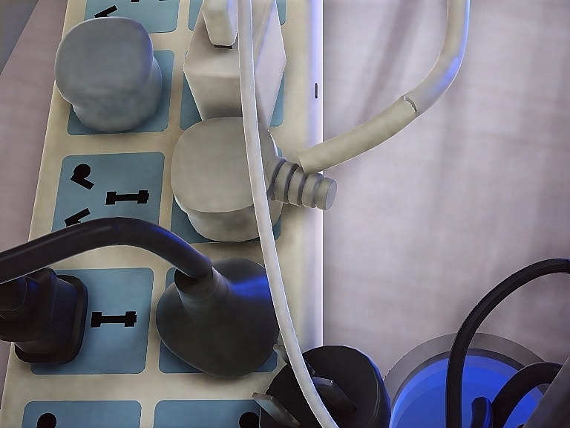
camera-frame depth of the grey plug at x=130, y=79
Roughly 28.5cm.

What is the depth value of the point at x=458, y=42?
Roughly 29.7cm.

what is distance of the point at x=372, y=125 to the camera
Roughly 25.8cm.

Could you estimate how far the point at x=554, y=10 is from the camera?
Roughly 34.6cm.

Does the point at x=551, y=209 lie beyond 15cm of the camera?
Yes.

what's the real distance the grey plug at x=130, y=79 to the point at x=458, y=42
Roughly 10.9cm.

